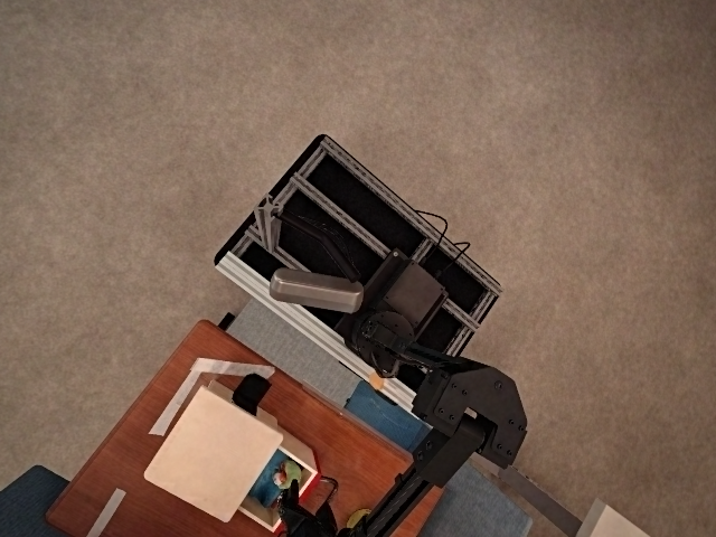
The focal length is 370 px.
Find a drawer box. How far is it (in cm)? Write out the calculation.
Position in the image: (218, 434)
Edges: (182, 413), (263, 467)
Size in pixels = sqrt((263 - 182)**2 + (467 - 413)**2) = 97 px
Actual size ~ 14.9 cm
Depth = focal length * actual size / size in pixels = 370 * 14.9 / 97 = 56.8 cm
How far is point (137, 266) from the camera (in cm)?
122.6
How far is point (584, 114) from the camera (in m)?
1.661
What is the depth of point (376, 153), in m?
1.430
